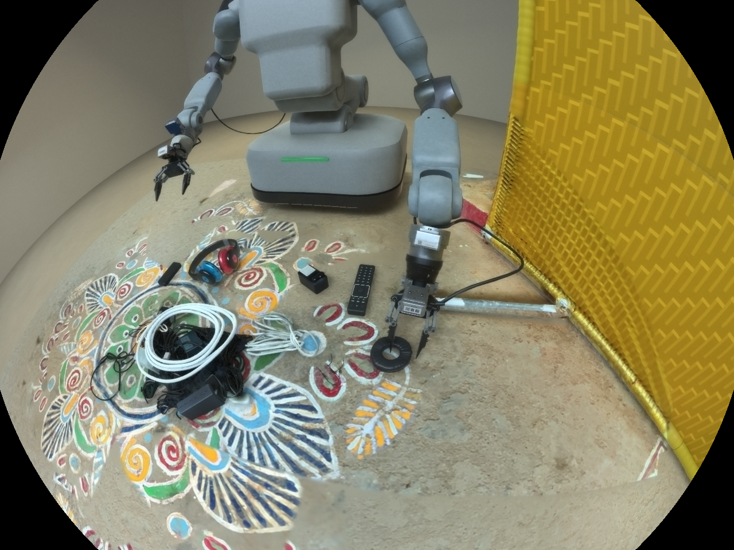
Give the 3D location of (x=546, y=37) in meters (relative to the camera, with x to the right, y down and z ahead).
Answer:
(0.374, -0.496, 0.299)

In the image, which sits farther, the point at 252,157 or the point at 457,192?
the point at 252,157

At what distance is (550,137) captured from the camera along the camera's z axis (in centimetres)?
43.8

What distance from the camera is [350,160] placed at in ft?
2.374

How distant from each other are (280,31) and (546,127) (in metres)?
0.673

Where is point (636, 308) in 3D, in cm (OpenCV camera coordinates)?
(59.0, 7.3, 36.1)

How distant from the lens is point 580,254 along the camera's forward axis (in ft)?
1.585

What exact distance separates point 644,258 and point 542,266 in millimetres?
305

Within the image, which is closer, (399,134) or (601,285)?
(601,285)

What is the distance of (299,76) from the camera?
0.536 m

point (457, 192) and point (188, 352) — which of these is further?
point (188, 352)

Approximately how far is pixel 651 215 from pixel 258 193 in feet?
3.629

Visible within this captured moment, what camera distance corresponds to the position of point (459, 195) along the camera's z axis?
1.369 feet

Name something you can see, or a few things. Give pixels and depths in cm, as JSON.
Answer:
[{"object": "black adapter", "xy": [313, 277], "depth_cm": 63.0}, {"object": "black power brick", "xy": [208, 397], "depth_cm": 39.6}, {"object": "black remote", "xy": [360, 308], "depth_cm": 59.7}, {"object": "black headphones", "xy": [206, 270], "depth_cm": 63.3}, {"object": "white cable coil", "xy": [163, 366], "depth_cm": 40.4}]

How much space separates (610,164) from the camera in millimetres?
331

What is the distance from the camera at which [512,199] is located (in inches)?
24.99

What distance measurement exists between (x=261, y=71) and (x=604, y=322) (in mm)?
1103

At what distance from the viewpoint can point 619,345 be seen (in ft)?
1.385
